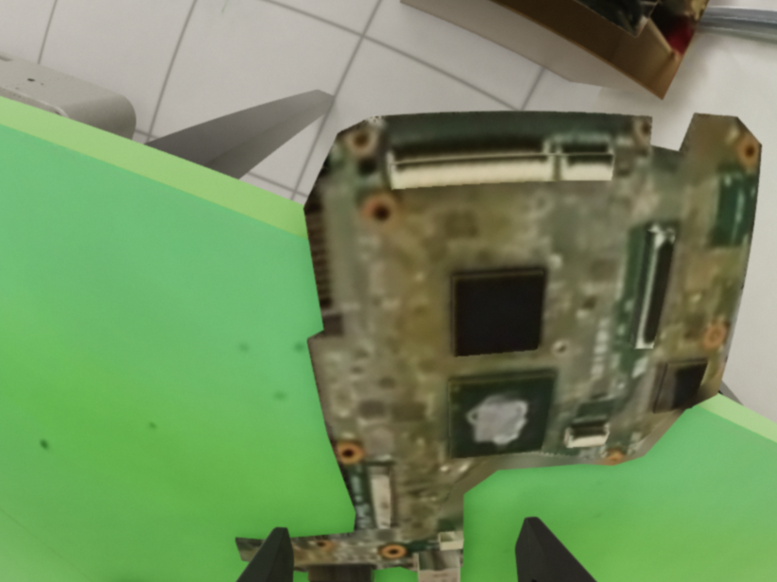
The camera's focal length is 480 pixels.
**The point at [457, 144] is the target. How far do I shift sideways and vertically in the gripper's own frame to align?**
Right by 0.7 cm, up by 8.8 cm.

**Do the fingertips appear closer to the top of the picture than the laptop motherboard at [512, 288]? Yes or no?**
No.

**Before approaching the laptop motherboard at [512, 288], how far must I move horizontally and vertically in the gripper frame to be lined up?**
Right by 1.8 cm, up by 6.3 cm.

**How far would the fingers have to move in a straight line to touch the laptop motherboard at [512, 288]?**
6.6 cm.

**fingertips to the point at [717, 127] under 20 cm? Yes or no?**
Yes.

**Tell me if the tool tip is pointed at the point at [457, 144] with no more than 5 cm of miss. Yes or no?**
No.

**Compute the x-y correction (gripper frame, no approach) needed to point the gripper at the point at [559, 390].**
Right by 3.3 cm, up by 3.8 cm.

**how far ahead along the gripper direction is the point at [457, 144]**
1.1 cm.

